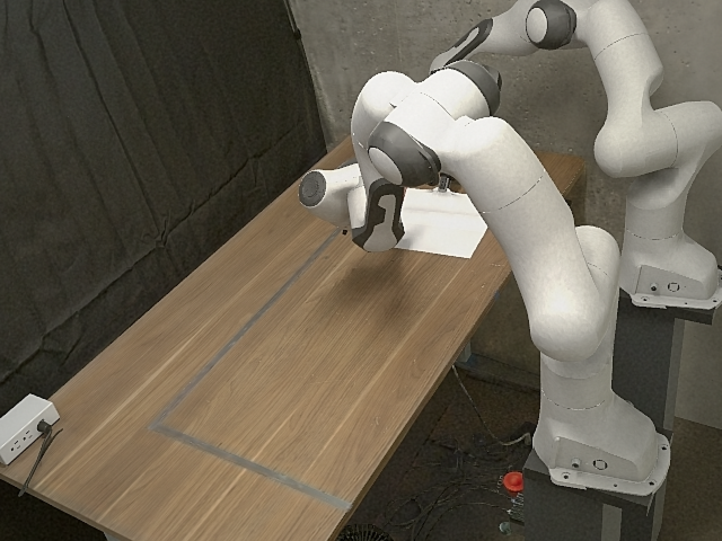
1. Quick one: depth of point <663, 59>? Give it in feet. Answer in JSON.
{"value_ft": 6.4}
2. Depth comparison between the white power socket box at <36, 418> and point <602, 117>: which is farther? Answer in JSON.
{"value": "point <602, 117>"}
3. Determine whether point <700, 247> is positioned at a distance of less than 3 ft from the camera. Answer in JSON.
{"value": false}
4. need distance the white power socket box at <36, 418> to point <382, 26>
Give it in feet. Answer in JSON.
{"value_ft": 4.6}
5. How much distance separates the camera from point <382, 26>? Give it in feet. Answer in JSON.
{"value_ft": 7.7}
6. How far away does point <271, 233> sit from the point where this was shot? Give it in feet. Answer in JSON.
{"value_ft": 7.0}
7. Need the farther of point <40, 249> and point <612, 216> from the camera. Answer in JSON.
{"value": "point <612, 216>"}
